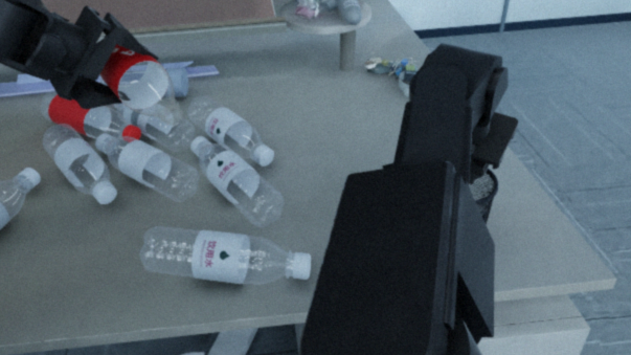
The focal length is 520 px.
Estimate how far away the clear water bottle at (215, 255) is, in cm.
63.9
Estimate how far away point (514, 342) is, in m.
0.656
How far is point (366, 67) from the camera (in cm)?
108.1
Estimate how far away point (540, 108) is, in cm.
230.6
